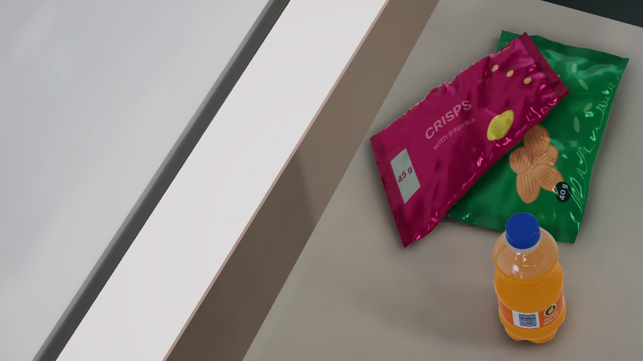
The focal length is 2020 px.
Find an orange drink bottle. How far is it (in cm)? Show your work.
Pixel: (540, 319)
Endpoints: (494, 289), (563, 282)
Apparent span = √((563 - 494)² + (289 - 282)²) = 69 px
True span ≈ 6.0 cm
Distance from the camera = focal length × true span / apparent span = 2020 × 6.0 / 69 = 175.7 cm
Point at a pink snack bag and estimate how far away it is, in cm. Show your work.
Pixel: (427, 184)
Endpoints: (386, 196), (550, 67)
Apparent span = √((550 - 386)² + (196 - 67)²) = 209 px
True span ≈ 19.7 cm
Distance from the camera = focal length × true span / apparent span = 2020 × 19.7 / 209 = 190.4 cm
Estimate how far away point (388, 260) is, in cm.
187.7
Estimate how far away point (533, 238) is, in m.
1.687
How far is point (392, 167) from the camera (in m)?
1.908
